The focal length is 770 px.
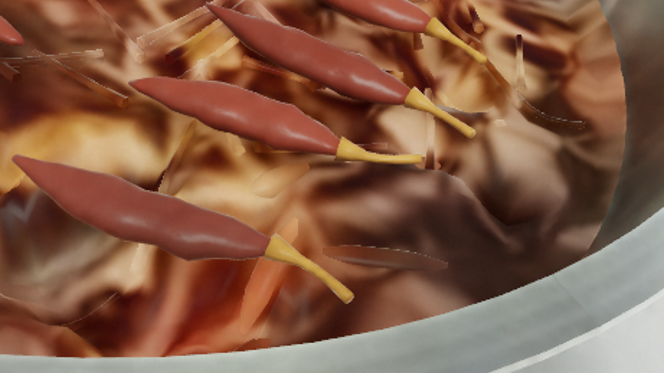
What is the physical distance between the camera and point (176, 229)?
12.0cm

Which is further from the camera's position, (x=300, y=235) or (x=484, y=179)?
(x=484, y=179)

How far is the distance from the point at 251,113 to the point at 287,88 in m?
0.02

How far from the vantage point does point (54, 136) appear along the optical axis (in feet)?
0.46

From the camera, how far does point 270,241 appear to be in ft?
0.41

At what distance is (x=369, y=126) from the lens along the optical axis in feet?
0.51

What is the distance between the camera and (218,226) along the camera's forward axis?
0.398 ft

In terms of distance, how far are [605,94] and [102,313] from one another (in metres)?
0.12

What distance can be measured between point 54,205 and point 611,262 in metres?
0.10

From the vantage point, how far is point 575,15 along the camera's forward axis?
194mm

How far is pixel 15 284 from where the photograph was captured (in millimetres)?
138

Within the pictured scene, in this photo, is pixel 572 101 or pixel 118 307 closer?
pixel 118 307

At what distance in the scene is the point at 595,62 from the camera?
0.596 ft

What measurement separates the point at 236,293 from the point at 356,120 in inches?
1.70

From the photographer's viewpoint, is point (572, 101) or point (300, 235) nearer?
point (300, 235)

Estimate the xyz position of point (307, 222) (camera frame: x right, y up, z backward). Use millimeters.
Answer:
(-4, -6, -135)

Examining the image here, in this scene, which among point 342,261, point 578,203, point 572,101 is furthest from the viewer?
point 572,101

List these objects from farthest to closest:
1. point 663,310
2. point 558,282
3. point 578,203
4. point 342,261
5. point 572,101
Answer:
point 663,310 > point 572,101 > point 578,203 > point 342,261 > point 558,282

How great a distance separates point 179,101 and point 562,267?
75 millimetres

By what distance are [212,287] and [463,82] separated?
3.07 inches

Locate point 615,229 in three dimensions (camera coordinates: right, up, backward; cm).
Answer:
(4.9, -0.8, -13.4)

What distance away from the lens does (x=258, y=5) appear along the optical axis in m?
0.17

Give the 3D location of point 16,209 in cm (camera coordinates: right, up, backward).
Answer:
(-5.7, -0.4, -13.7)
